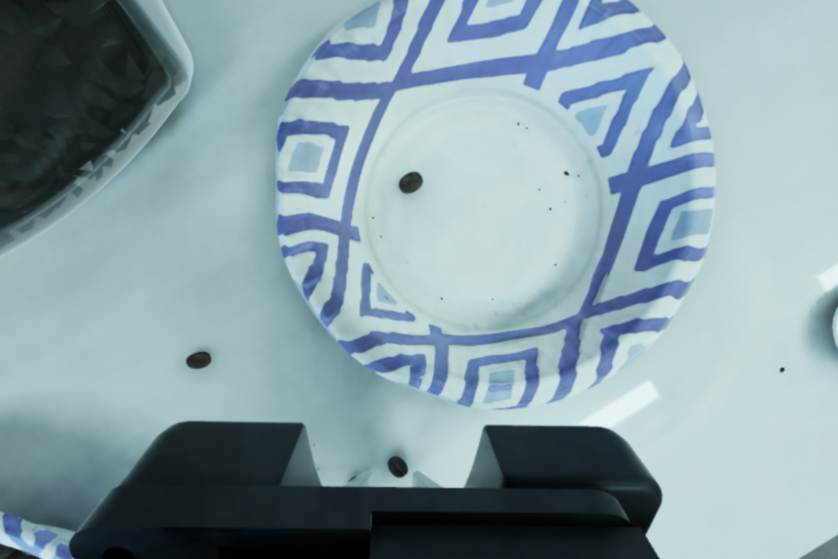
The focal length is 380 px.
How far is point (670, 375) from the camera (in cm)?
16.8
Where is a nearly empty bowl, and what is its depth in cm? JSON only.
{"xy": [559, 298], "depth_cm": 15.8}
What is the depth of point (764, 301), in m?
0.167
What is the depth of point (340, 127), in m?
0.135
